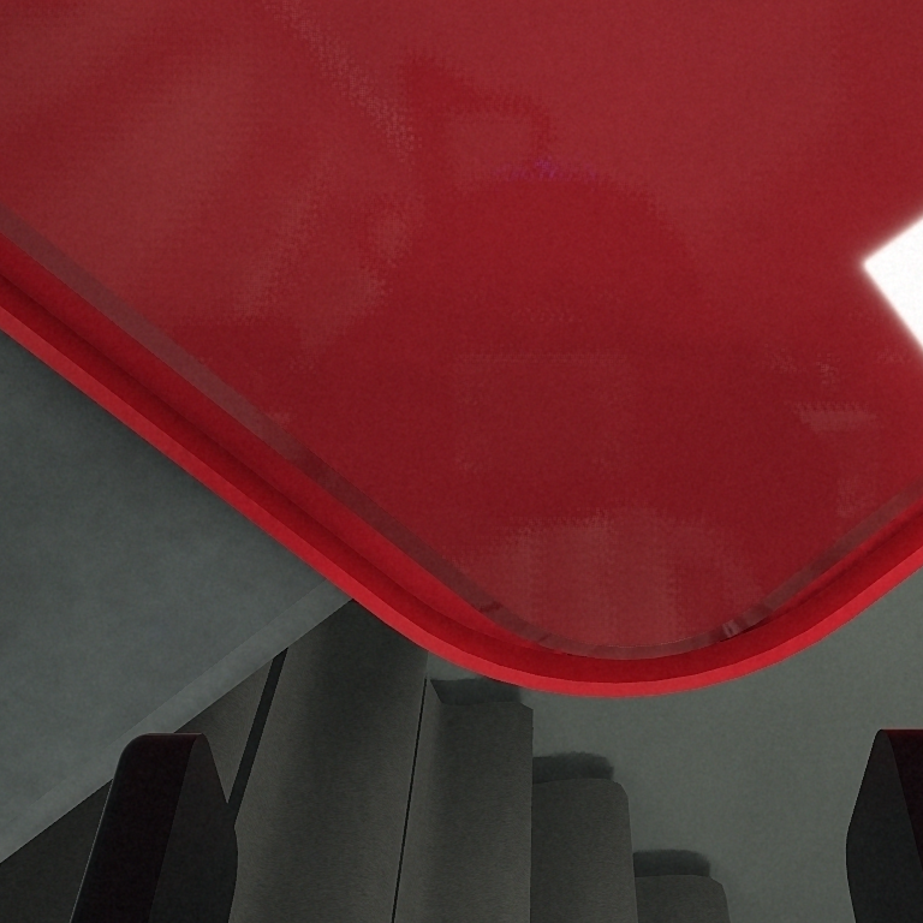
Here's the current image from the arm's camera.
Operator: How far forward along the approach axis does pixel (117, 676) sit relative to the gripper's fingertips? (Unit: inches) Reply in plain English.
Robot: Something like 1.4 inches.
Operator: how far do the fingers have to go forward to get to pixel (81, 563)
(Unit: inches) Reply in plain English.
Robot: 1.6 inches ahead.
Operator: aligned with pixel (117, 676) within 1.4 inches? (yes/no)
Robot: No.
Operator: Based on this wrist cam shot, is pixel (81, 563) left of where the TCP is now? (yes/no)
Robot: Yes.
